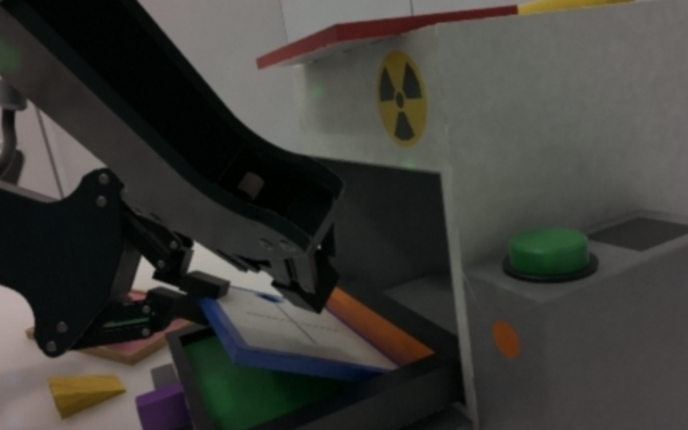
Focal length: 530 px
distance from camera to the red-bordered white panel at column 334, row 39 (mm)?
Answer:
It's roughly 181 mm from the lens.
how far away is the blue-framed rectangular panel at column 278, row 335 from the camera in this shot
Answer in mm.
Answer:
Roughly 214 mm from the viewpoint.
Is the point at column 254, row 167 nearer the camera than the point at column 386, row 357, or is it the reverse?
Answer:
the point at column 254, row 167
Depth-wise, the point at column 509, row 357 or the point at column 152, row 58: which comes first?
Answer:
The point at column 152, row 58 is the nearer one.
Give me the depth of the point at column 581, row 60. Answer in mm.
Answer:
I'd estimate 198 mm.
What's the as-the-crow-flies distance from the red-bordered white panel at column 334, row 39 to the blue-framed rectangular panel at column 278, row 335 (mm)?
Answer:
It comes to 117 mm.
